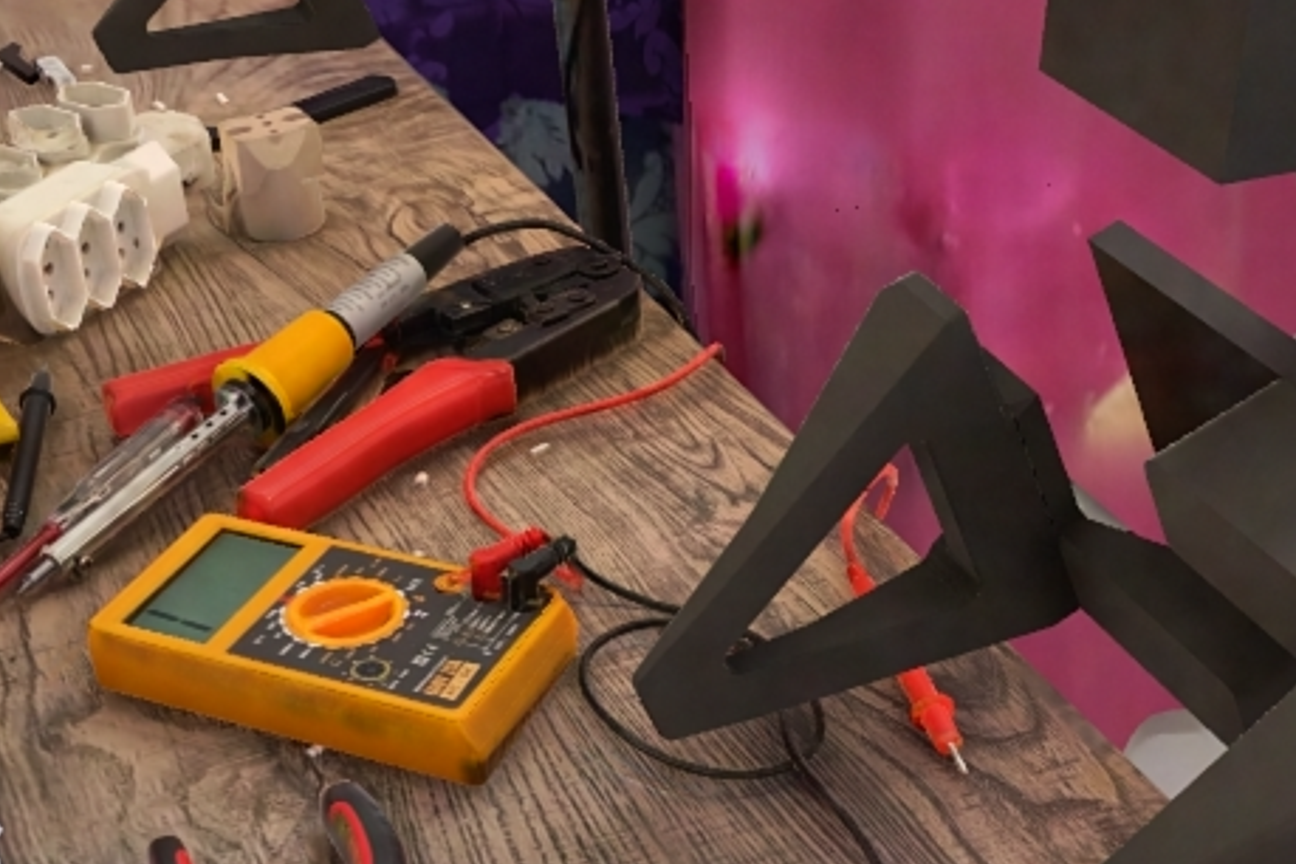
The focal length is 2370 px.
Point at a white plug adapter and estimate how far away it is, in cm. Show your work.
Pixel: (43, 249)
Endpoints: (42, 181), (105, 309)
Size in the image = sqrt((105 - 42)^2 + (309 - 181)^2) = 143 px
Actual size ≈ 5.3 cm
Distance = focal length * actual size / size in the image = 2370 * 5.3 / 143 = 87.8 cm
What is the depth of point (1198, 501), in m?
0.321
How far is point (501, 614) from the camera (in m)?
0.664
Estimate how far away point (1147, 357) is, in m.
0.373
